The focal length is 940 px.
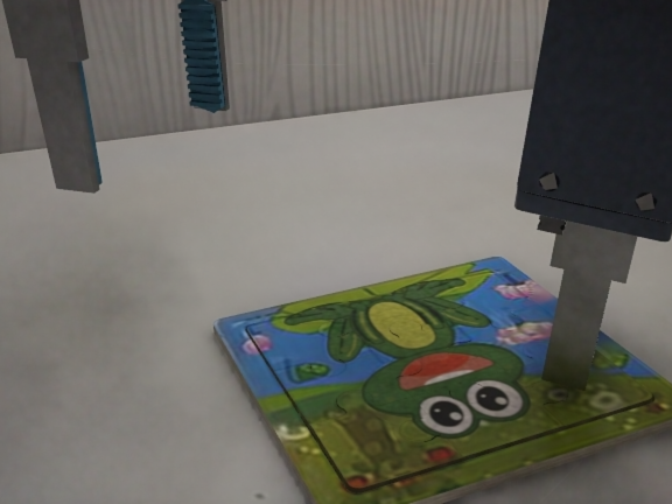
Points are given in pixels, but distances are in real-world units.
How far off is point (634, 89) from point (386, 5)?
500mm

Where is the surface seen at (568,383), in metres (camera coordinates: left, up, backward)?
(-0.088, -0.050, -0.355)

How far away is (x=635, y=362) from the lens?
37.6 centimetres

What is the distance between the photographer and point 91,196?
0.585 metres

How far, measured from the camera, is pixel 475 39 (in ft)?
2.426

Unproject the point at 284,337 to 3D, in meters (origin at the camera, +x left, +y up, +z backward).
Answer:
(0.022, -0.037, -0.408)

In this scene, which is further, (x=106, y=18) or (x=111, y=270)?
(x=106, y=18)

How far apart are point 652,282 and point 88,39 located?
1.385 ft

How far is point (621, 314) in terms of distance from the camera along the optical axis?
0.422 meters

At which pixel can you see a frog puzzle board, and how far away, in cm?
(408, 491), 31.2 cm

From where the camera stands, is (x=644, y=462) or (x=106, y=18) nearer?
(x=644, y=462)

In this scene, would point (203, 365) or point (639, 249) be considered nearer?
point (203, 365)

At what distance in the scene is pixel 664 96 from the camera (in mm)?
231

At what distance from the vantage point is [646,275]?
0.454 meters

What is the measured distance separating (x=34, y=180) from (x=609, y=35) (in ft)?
1.529

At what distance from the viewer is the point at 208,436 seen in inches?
13.95

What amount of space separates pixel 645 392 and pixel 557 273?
114 millimetres

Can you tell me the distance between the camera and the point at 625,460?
1.078 ft
